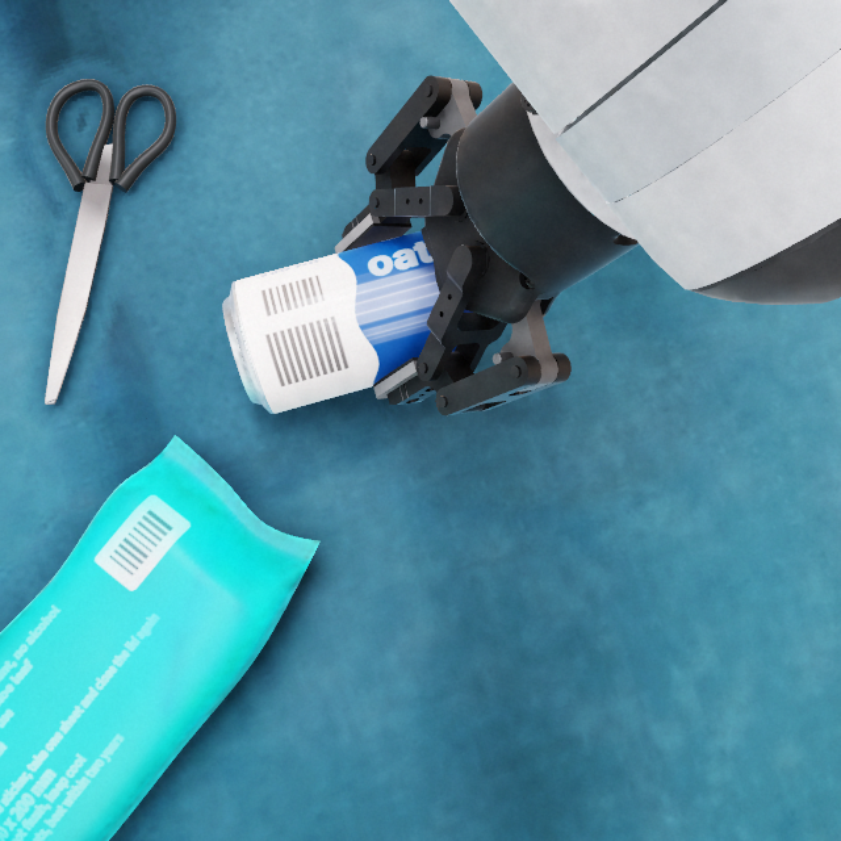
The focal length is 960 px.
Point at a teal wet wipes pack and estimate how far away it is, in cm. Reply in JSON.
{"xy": [206, 559], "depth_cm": 43.3}
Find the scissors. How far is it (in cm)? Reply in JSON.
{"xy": [91, 229], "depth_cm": 49.7}
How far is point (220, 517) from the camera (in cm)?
45.2
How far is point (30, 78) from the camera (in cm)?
52.1
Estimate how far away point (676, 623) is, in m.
0.48
